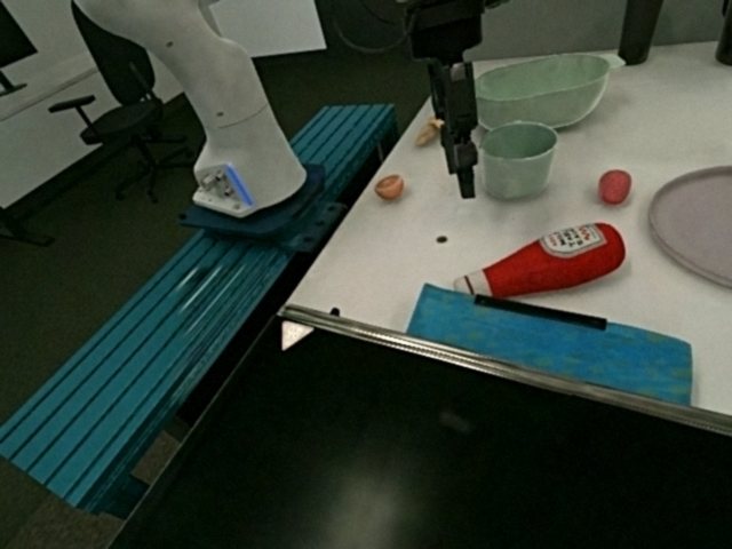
Query: Please report the distance between the lens and the green cup seen at (528,166).
(A) 634 mm
(B) 326 mm
Result: A
Query: How far is the ketchup bottle seen at (562,252) away from the green cup seen at (528,166)?
(A) 43 mm
(B) 201 mm
(C) 121 mm
(D) 72 mm
Result: B
Query: Can you tell me which is farther away, the ketchup bottle seen at (562,252) or the surface at (213,438)?
(A) the surface at (213,438)
(B) the ketchup bottle seen at (562,252)
Result: B
Query: Measure the surface at (730,65) to the surface at (539,439), straight line.
(A) 3805 mm
(B) 1999 mm
(C) 1050 mm
Result: C
Query: is the camera less than 300 mm away from the surface at (539,439)
(A) Yes
(B) No
Result: A
Query: Give the depth of the surface at (172,8) relative to the camera.
(A) 1025 mm
(B) 2211 mm
(C) 475 mm
Result: C
Query: Find the distance between the surface at (415,191) and the camera.
(A) 412 mm
(B) 780 mm
Result: B
Query: What's the distance between the surface at (172,8) and the surface at (213,438)?
(A) 271 mm
(B) 492 mm
(C) 150 mm
(D) 892 mm
Result: B
